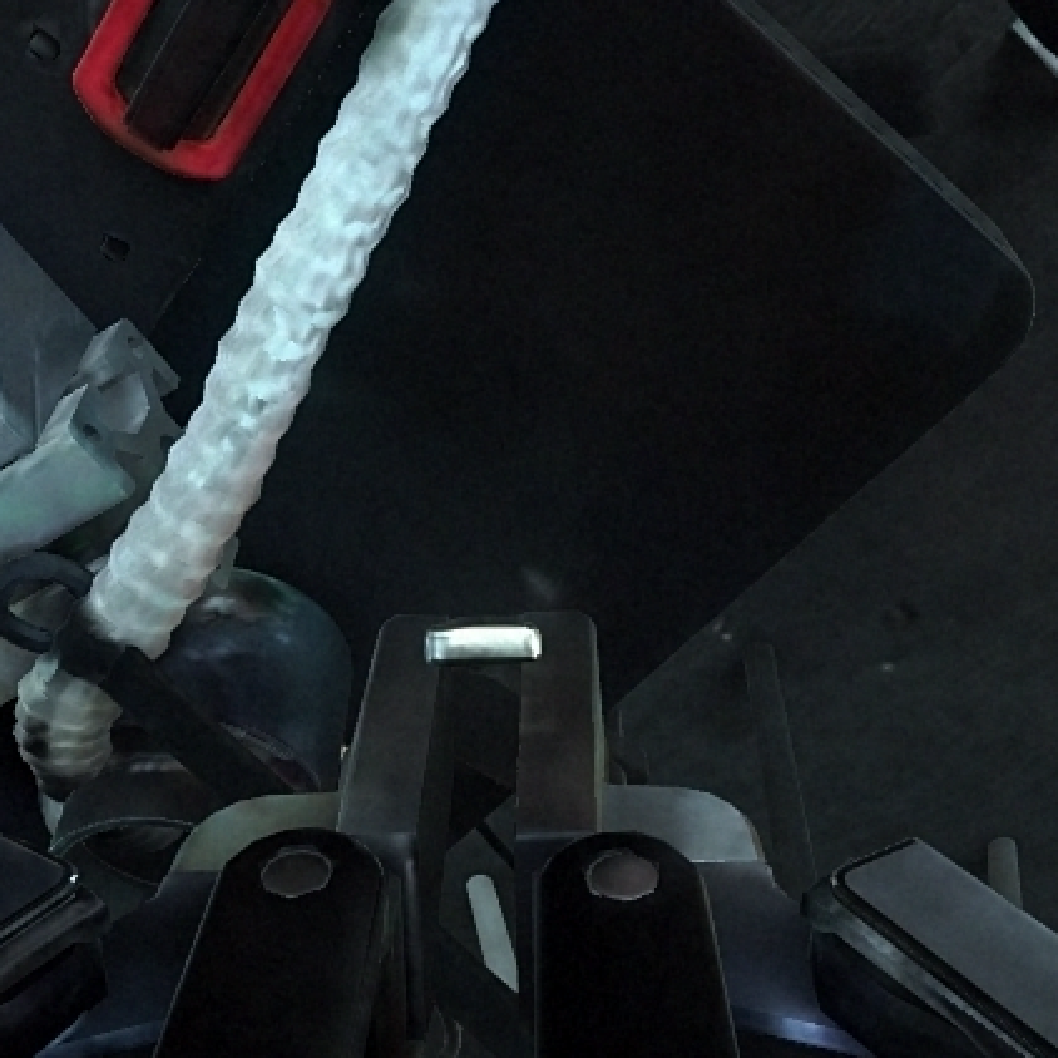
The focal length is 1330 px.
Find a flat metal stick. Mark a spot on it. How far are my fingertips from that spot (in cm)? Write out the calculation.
Where the fingertips would meet: pixel (489, 695), depth ≈ 13.7 cm
Flat metal stick: pixel (472, 648), depth ≈ 12.1 cm
Forward = object depth − fingertip depth = 12.1 − 13.7 = -1.6 cm
Right of the fingertips ≈ -0.1 cm
Down from the fingertips ≈ -0.6 cm
Distance = √(forward² + right² + down²) = √((-1.6)² + (-0.1)² + (-0.6)²) = 1.7 cm
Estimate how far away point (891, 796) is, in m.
1.511
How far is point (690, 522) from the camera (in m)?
0.294
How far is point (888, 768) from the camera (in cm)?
148.4
